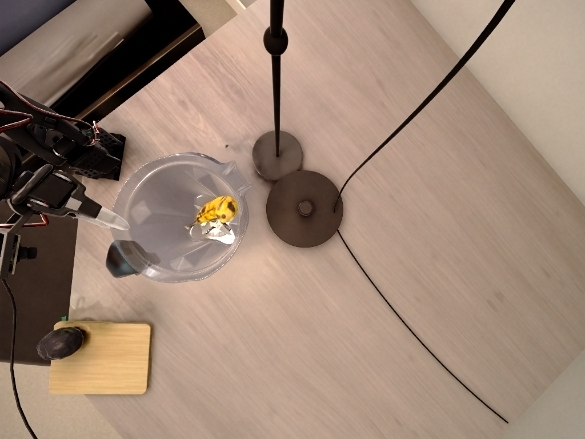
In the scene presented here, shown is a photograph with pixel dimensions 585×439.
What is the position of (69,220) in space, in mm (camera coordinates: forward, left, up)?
(702, 704, -3)

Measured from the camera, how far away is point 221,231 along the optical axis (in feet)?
1.60

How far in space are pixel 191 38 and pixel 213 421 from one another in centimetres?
143.3

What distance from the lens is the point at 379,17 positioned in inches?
21.69

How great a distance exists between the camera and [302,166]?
527 millimetres

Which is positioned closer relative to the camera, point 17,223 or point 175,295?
point 17,223

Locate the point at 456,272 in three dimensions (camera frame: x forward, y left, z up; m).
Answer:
(0.542, -0.399, -0.130)

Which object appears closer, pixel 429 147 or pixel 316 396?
pixel 316 396

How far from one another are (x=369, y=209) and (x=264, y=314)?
34.9 centimetres

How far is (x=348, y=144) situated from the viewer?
0.54 metres

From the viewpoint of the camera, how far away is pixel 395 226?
0.54m

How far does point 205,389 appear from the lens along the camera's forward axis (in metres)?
0.50

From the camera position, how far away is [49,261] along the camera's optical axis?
0.69m

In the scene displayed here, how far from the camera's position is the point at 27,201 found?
227mm

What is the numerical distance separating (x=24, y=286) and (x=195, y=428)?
685mm

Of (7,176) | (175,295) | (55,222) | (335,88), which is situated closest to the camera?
(7,176)

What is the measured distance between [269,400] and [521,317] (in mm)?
640
